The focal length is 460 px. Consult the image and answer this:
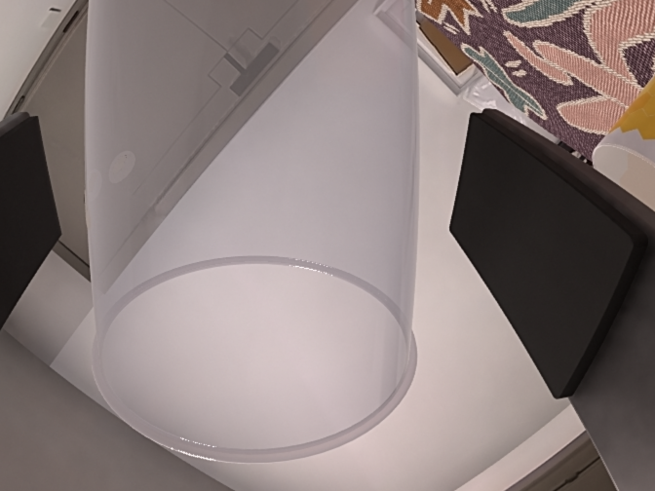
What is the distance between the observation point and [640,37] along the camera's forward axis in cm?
20.4

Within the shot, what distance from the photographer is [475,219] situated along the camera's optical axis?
91 mm

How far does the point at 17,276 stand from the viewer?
2.74 inches

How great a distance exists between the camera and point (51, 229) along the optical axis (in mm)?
85

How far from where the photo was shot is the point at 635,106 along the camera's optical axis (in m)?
0.10

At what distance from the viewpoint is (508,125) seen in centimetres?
8.1

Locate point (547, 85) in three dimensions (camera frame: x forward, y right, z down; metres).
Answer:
(0.387, 0.213, -0.149)

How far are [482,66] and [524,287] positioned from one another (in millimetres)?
507

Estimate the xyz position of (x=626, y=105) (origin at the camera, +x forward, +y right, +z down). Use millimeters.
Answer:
(283, 226, -100)

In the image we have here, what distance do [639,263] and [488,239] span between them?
37 millimetres

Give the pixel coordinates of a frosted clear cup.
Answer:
(236, 59)

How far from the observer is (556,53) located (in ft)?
1.05

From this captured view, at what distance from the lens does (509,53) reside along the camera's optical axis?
397 millimetres

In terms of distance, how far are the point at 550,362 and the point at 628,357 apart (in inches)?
0.58
